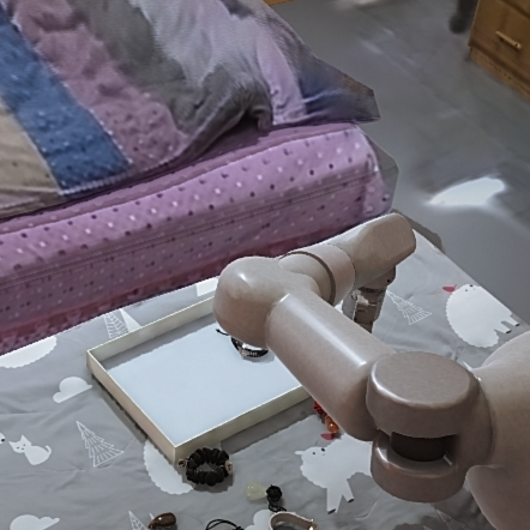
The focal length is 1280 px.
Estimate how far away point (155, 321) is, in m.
2.07
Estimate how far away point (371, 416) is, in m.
1.33
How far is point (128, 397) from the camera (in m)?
1.93
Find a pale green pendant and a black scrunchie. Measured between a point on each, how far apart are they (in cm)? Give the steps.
Pale green pendant: pixel (257, 493), depth: about 184.2 cm
Black scrunchie: pixel (218, 456), depth: about 187.8 cm
Offset across the image: about 7.2 cm
Depth offset = 187.8 - 184.2 = 3.6 cm
Straight-line distance = sqrt(offset across the image^2 + depth offset^2) = sqrt(7.2^2 + 3.6^2) = 8.0 cm
